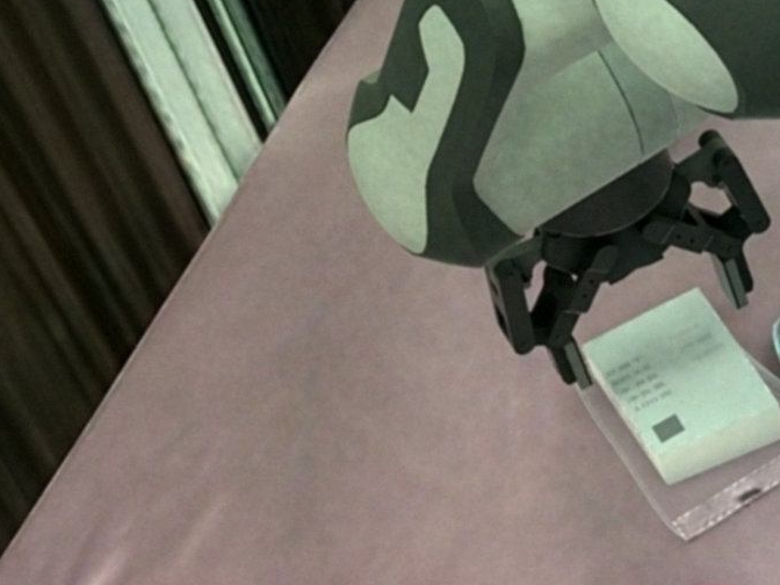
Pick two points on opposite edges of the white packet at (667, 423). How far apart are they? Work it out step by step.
Physical size ≈ 8.9 cm
Opposite edges: (619, 456), (758, 363)
Size in pixels = √((758 − 619)² + (456 − 363)²) = 167 px
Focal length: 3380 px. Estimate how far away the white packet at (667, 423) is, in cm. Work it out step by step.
Distance from the camera = focal length × physical size ÷ size in pixels = 3380 × 8.9 ÷ 167 = 180.1 cm
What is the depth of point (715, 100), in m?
1.125
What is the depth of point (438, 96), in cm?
139.9
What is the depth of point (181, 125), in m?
2.106
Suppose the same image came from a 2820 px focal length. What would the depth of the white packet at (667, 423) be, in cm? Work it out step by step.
Distance from the camera = focal length × physical size ÷ size in pixels = 2820 × 8.9 ÷ 167 = 150.3 cm
